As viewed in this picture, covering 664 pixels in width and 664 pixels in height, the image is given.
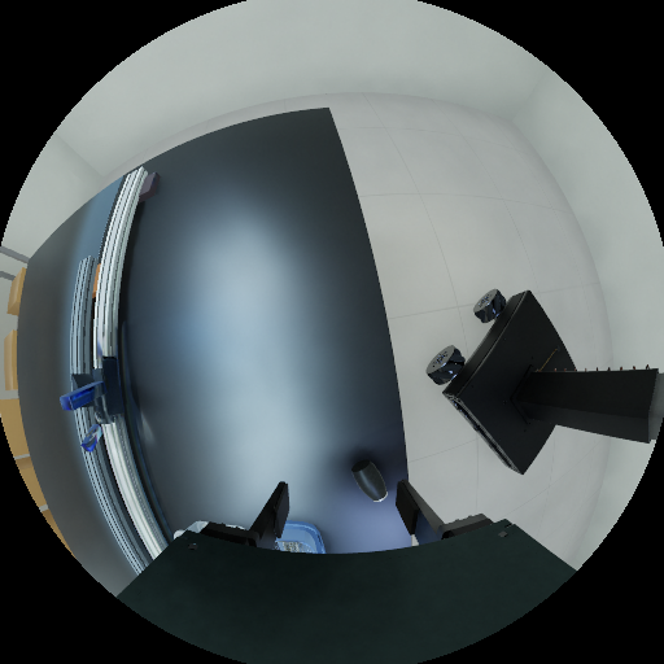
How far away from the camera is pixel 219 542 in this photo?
63 millimetres

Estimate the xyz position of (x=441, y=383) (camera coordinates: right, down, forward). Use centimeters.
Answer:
(41.6, 19.5, 81.7)

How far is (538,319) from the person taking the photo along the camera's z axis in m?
0.701

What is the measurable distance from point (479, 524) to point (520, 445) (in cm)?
94.6

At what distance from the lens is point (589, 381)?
0.369m

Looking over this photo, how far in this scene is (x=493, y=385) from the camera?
672 mm

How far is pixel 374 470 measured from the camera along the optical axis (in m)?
0.209

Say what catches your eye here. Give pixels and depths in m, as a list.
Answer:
- black barrel-shaped cylinder [365, 472]: 0.205 m

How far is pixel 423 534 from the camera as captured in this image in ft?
0.299

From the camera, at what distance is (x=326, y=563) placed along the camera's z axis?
59mm

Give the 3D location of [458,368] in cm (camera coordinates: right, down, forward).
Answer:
(46.6, 13.6, 77.7)

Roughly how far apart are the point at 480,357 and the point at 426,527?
0.805 m

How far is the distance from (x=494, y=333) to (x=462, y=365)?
0.180 metres

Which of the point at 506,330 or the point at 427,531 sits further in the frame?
the point at 506,330

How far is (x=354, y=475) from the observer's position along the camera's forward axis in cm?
20.9

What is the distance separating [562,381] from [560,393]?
49 millimetres

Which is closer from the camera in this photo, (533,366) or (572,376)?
(572,376)

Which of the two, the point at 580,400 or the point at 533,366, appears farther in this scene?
the point at 533,366
